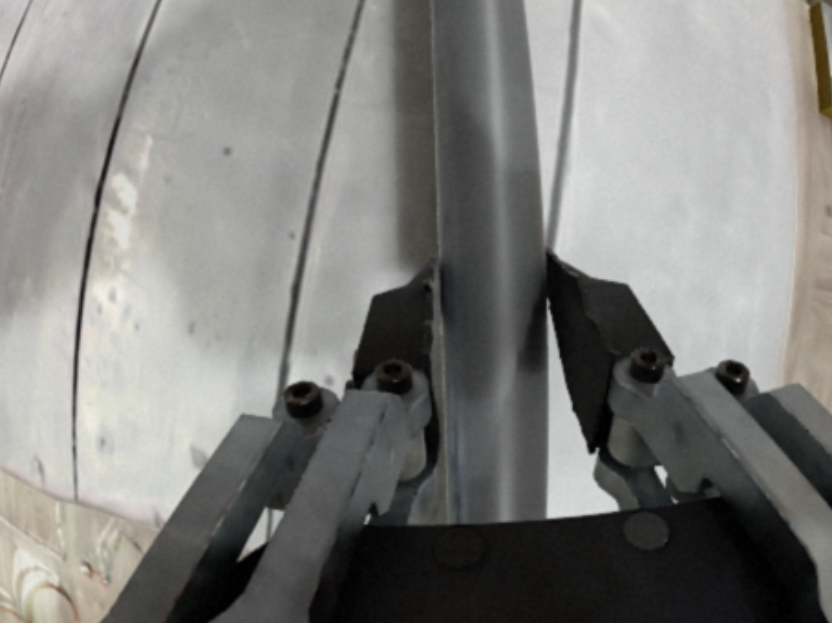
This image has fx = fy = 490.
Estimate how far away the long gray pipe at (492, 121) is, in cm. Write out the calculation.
Real span ≈ 2.5 cm
Endpoints: (435, 123), (537, 120)
Apparent span = sqrt((537 - 435)^2 + (123 - 120)^2) = 102 px
Depth = focal length * real span / apparent span = 490 * 2.5 / 102 = 12.0 cm
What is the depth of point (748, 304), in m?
0.176
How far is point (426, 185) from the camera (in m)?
0.168
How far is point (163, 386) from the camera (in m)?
0.164
